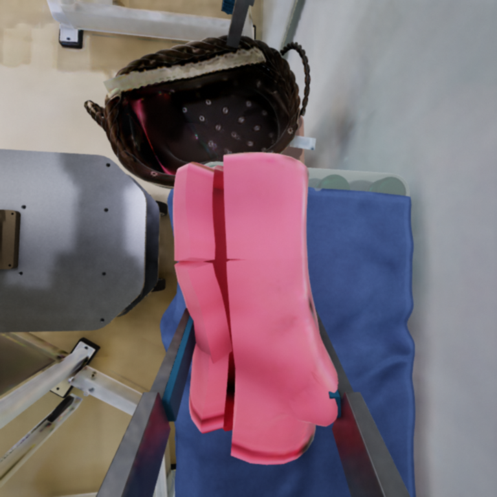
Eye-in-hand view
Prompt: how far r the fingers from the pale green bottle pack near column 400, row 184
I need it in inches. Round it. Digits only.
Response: 9

